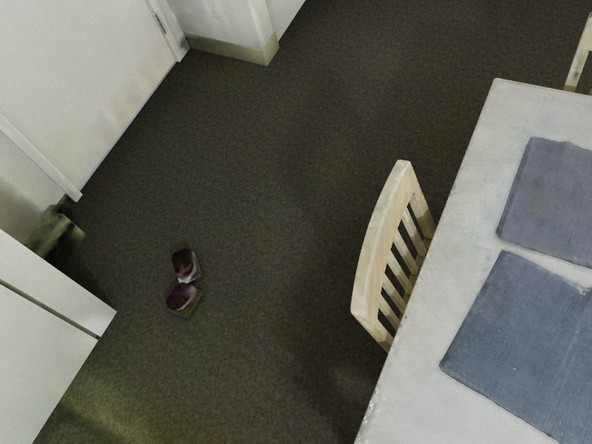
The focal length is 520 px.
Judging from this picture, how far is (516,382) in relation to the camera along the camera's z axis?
42.88 inches

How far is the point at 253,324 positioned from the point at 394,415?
1029 millimetres

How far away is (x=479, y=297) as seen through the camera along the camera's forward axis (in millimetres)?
1191

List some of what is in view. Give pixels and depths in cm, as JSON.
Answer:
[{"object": "shoe", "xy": [183, 290], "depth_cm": 208.4}, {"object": "chair", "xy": [364, 293], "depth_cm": 112.1}]

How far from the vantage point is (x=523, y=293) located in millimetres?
1178

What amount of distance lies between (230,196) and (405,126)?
0.874 meters

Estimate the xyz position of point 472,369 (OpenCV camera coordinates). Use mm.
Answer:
(383, 319, 1117)

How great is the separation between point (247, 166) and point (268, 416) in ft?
3.723

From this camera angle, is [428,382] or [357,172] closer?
[428,382]

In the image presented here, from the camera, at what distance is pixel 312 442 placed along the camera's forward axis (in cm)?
180.9

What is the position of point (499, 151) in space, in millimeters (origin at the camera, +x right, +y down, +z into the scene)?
(542, -188, 1373)

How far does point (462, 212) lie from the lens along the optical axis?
1306 millimetres

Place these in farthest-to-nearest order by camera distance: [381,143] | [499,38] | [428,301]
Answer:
[499,38] > [381,143] > [428,301]

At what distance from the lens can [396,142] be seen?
2365 millimetres

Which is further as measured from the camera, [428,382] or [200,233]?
[200,233]

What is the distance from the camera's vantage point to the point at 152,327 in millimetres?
2134

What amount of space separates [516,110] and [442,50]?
4.238 feet

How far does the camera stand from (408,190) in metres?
1.296
